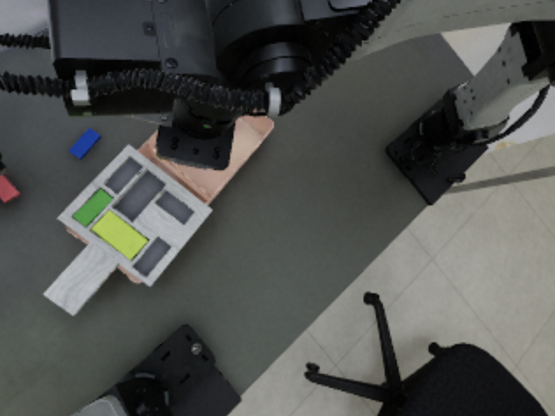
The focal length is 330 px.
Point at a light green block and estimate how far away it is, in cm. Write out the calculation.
Position in the image: (122, 234)
Edge pixels: (101, 219), (140, 250)
Apparent span = sqrt((140 - 101)^2 + (250 - 219)^2) = 50 px
Actual span: about 5.9 cm
Distance from the camera = focal length * actual span / apparent span = 330 * 5.9 / 50 = 38.9 cm
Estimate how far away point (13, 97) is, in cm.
46.3
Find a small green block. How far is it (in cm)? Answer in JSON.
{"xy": [92, 213], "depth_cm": 38.8}
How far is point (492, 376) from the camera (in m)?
0.856
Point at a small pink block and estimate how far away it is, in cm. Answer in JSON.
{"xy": [4, 192], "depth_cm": 43.6}
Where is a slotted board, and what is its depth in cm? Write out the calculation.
Position in the image: (158, 202)
Edge pixels: (70, 205), (157, 276)
Apparent span = sqrt((157 - 70)^2 + (276 - 205)^2) = 112 px
Actual span: about 13.1 cm
Distance from the camera = focal length * actual span / apparent span = 330 * 13.1 / 112 = 38.6 cm
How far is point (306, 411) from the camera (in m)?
1.196
